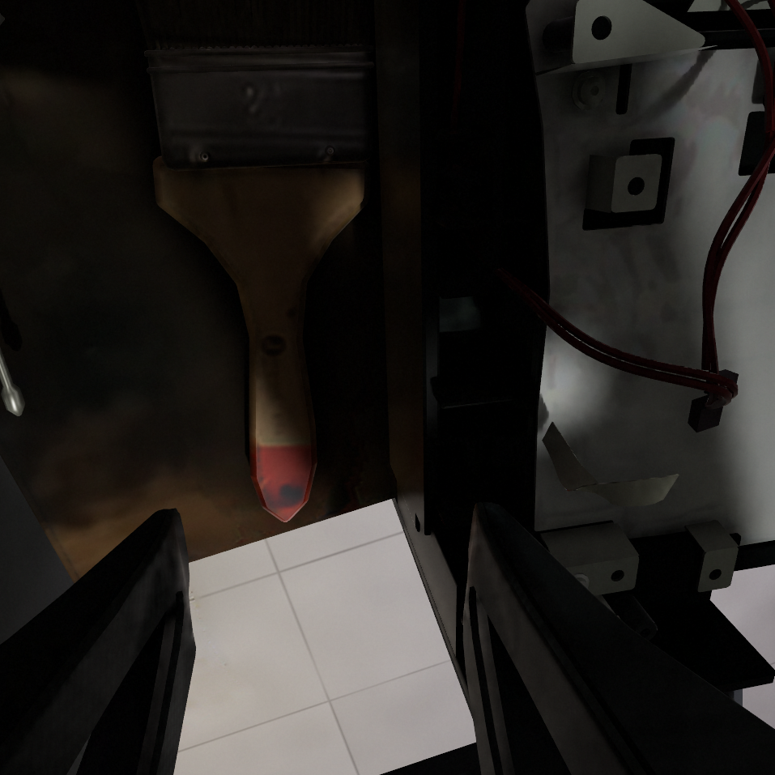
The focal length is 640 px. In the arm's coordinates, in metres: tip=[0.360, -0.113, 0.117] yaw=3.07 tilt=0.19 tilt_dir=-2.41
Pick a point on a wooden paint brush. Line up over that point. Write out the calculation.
Wooden paint brush: pixel (238, 60)
Where the gripper would land: (282, 313)
Error right in the image ~ -0.008 m
Error up in the image ~ 0.074 m
Image right, in the arm's axes = (cos(yaw), sin(yaw)) = (cos(3.07), sin(3.07)) = (-0.997, 0.072)
Image up, in the arm's axes = (-sin(yaw), cos(yaw)) = (-0.072, -0.997)
Move = error right * image right + error up * image up = -0.008 * (-0.997, 0.072) + 0.074 * (-0.072, -0.997) = (0.003, -0.074) m
Goal = tip + move = (0.360, -0.113) + (0.003, -0.074) = (0.363, -0.187) m
Distance to move = sqrt(0.003**2 + (-0.074)**2) = 0.074 m
Lined up already (within 0.02 m)? 0.074 >= 0.02, so no
